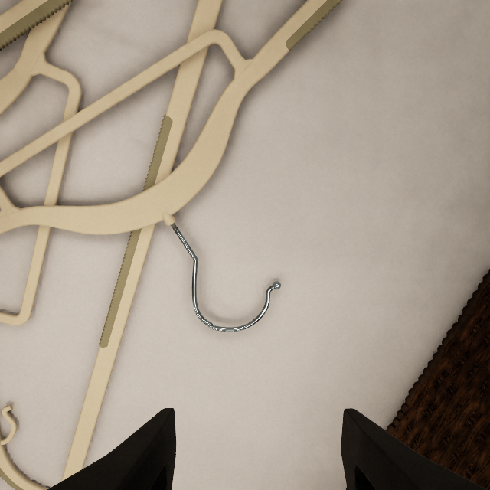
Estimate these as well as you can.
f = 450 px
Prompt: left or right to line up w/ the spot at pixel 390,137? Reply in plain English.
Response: I'd say right.

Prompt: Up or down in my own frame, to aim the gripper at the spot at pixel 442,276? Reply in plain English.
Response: The gripper should go down.

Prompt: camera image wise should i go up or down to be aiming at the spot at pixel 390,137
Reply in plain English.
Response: Up, toward the spot at pixel 390,137.

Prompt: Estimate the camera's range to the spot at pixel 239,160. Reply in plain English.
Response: About 25.4 cm from the camera.

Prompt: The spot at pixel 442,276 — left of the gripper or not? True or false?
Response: false

